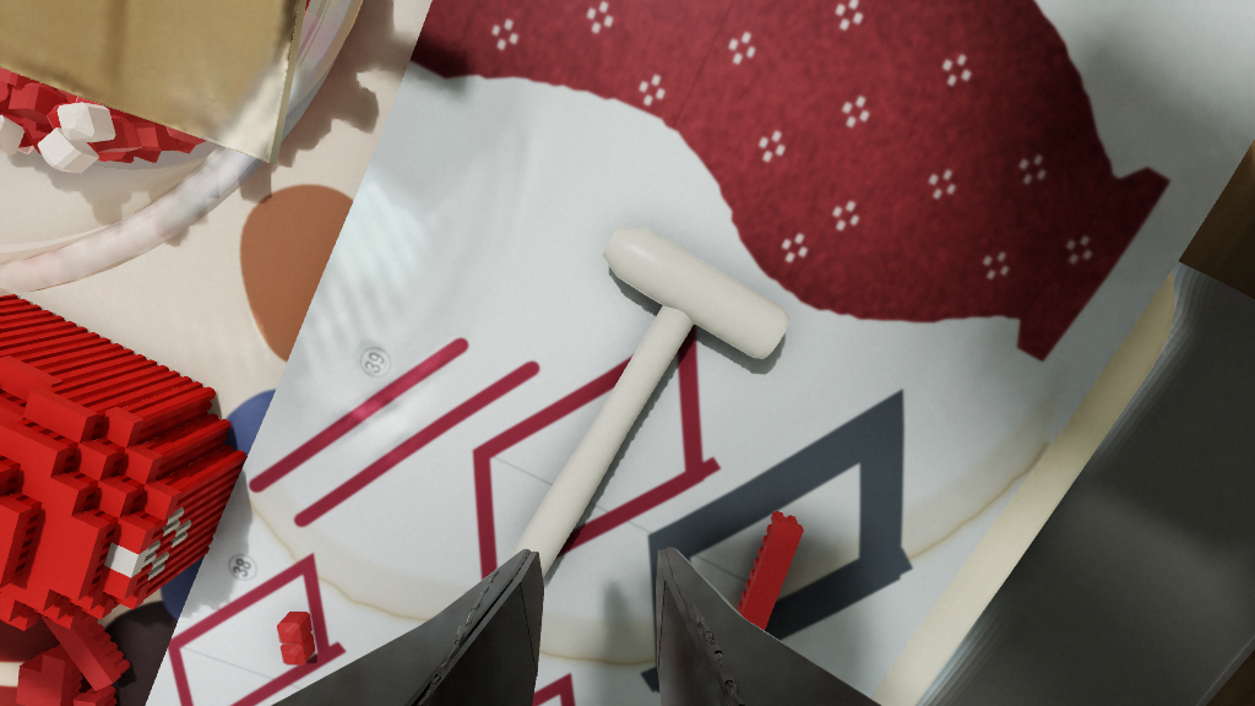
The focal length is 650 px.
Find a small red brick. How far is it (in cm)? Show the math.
Location: (297, 634)
Edge pixels: (291, 611), (300, 665)
Size in pixels = √((300 − 291)² + (665 − 611)²) = 55 px
Actual size ≈ 1.5 cm
Distance = focal length × actual size / size in pixels = 650 × 1.5 / 55 = 17.7 cm
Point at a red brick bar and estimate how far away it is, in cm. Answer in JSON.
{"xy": [759, 606], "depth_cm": 17.3}
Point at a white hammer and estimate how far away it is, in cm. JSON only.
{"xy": [704, 297], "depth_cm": 15.0}
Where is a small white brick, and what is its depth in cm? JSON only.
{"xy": [93, 118], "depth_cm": 13.8}
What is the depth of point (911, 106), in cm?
15.1
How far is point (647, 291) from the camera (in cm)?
15.3
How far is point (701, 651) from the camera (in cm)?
6.1
